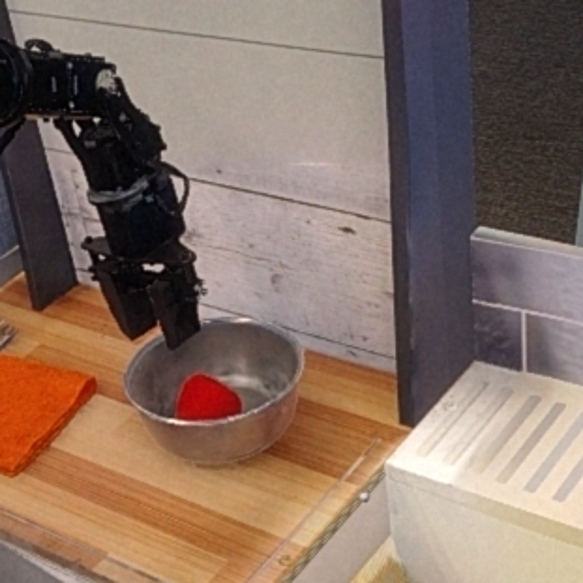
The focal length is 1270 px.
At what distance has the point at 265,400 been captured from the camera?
85.3 cm

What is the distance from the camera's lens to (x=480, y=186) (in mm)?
2138

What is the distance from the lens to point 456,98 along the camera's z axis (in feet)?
2.475

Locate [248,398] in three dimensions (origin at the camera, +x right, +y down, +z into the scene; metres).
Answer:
(-0.029, 0.072, 0.857)

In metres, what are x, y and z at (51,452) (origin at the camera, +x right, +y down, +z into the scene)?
(-0.159, 0.107, 0.834)

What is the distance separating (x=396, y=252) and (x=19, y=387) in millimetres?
299

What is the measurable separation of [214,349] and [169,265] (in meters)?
0.111

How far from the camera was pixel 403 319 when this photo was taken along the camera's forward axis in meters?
0.773

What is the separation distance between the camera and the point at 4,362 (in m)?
0.915

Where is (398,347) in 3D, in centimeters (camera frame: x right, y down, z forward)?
(6.5, 3.5, 78.6)

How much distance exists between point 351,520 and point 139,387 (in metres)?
0.169

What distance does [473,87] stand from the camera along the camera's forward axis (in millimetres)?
2459

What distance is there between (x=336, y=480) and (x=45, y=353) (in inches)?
10.70

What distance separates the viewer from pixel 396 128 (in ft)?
2.339

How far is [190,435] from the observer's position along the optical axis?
777mm

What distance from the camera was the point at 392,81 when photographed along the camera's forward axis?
2.298ft

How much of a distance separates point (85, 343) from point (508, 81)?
167.2cm

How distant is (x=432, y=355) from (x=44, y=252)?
1.086 feet
